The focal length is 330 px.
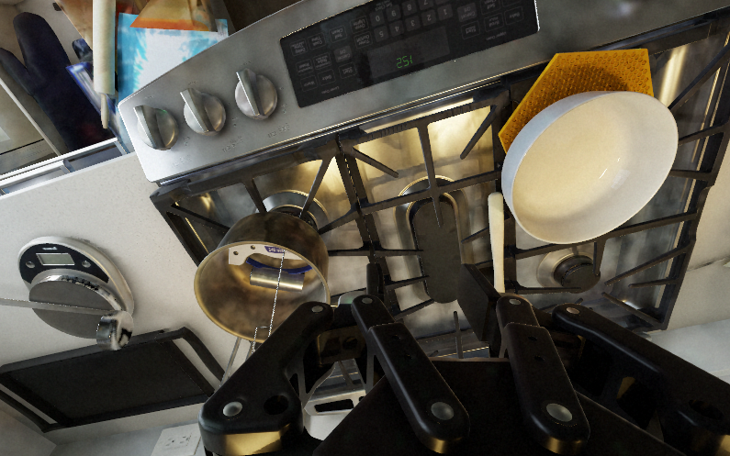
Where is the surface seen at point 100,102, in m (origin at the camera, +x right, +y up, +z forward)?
(-0.790, 0.369, 0.986)

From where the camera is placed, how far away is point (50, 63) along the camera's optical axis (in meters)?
0.933

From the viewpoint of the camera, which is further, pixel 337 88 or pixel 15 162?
pixel 15 162

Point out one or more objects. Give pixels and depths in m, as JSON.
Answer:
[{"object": "black tray", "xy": [132, 377], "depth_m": 0.683}, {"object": "white bowl", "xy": [581, 144], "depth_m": 0.429}, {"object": "dark oven mitt", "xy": [45, 72], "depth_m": 0.938}, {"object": "gray drawer", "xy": [66, 168], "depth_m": 0.546}]

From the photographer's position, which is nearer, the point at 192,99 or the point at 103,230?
the point at 192,99

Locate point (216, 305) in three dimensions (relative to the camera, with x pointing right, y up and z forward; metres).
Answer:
(-0.207, -0.109, 0.441)

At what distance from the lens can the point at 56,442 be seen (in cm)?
82.9

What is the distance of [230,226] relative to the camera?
56.5 centimetres

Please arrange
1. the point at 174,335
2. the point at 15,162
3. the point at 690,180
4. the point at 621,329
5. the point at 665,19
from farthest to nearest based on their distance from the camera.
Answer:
the point at 15,162
the point at 174,335
the point at 690,180
the point at 665,19
the point at 621,329

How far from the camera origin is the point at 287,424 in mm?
71

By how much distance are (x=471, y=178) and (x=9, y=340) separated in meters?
0.941

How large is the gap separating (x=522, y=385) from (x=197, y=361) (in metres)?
0.777

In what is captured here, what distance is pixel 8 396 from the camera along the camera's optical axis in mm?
695

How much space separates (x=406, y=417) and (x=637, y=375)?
0.073 m

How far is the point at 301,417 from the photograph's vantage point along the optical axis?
0.075 m

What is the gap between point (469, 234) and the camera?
1.951ft

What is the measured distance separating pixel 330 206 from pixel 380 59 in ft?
0.768

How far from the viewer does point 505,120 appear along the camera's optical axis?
45.4cm
